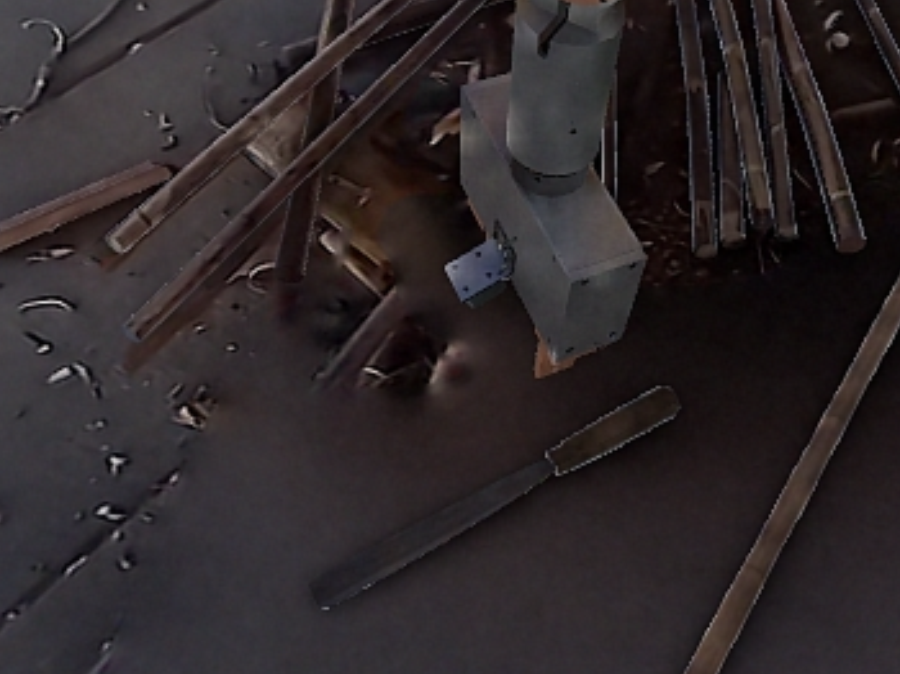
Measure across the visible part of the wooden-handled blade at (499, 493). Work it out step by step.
Physical span ≈ 32.6 cm
Endpoints: (314, 597), (675, 396)
Span in the image = √((675 − 314)² + (597 − 396)²) = 413 px
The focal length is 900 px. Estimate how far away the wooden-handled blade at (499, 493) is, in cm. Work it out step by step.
Depth = focal length × physical span / span in the image = 900 × 32.6 / 413 = 71.0 cm
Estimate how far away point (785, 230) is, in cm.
87.2
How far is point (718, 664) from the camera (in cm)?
64.4
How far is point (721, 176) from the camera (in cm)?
91.6
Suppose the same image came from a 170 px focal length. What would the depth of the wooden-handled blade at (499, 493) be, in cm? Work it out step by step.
Depth = focal length × physical span / span in the image = 170 × 32.6 / 413 = 13.4 cm
